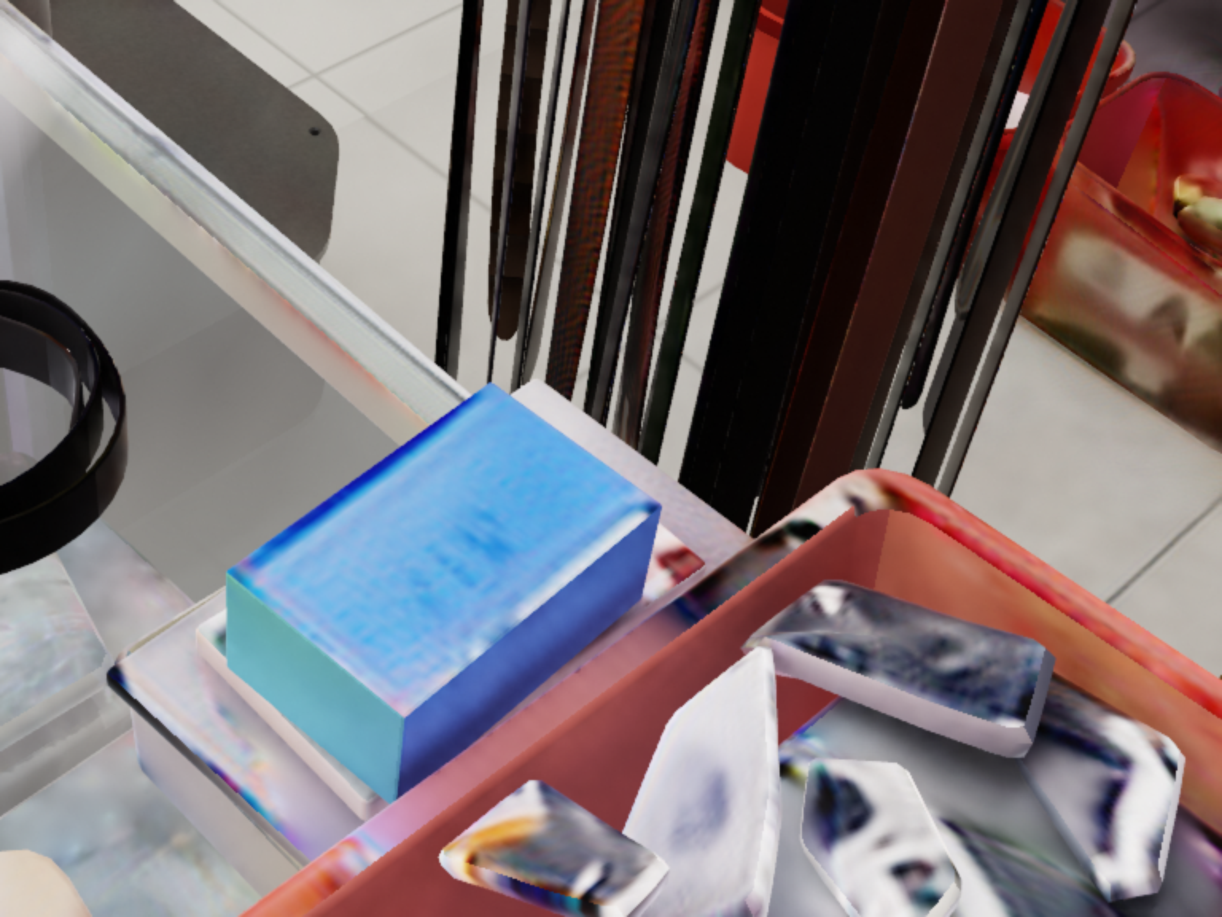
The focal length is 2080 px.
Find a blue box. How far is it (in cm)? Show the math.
Position in the image: (486, 548)
Edges: (283, 714), (589, 452)
Size in the image = sqrt((589 - 283)^2 + (714 - 452)^2) = 403 px
Real size ≈ 15.3 cm
Depth = focal length * real size / size in the image = 2080 * 15.3 / 403 = 79.0 cm
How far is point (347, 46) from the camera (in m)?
2.716
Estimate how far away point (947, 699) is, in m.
0.758
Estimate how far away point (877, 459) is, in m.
1.680
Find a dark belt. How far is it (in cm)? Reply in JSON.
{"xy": [27, 336], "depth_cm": 98.2}
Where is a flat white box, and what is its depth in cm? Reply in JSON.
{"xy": [207, 648], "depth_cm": 79.7}
